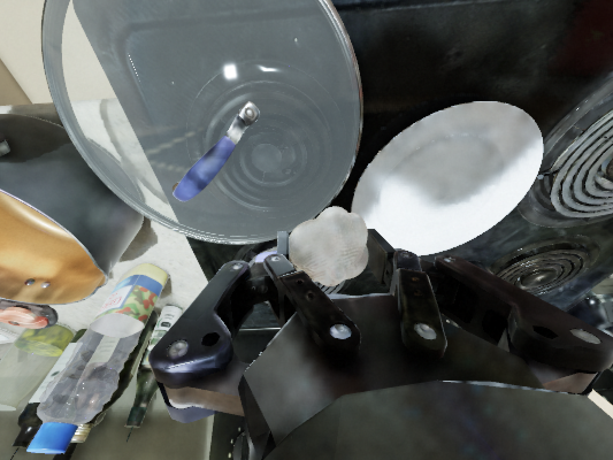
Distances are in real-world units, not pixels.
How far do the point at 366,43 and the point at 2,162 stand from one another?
0.359 m

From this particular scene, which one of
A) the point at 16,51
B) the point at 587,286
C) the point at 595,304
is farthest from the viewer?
the point at 595,304

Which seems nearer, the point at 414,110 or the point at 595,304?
the point at 414,110

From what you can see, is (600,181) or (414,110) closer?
(414,110)

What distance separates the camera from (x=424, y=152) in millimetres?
285

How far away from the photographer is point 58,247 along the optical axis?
353 mm

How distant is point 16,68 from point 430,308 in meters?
0.630

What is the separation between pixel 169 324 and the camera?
503mm

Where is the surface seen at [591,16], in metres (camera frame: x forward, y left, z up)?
(0.223, -0.245, 0.186)

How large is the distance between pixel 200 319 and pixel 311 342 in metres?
0.039

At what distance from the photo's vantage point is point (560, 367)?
0.078 metres

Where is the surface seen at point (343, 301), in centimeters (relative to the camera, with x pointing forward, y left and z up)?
(9.2, -1.3, -2.8)

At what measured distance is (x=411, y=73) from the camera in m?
0.236

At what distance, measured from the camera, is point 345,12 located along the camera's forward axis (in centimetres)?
19.9

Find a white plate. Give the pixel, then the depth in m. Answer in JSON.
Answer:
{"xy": [419, 197], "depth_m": 0.328}

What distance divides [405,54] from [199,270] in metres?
0.478

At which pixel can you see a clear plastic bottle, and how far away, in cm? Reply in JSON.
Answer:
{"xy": [112, 332], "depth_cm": 33.1}

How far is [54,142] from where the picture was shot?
0.787 ft

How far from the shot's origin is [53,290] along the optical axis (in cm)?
31.0
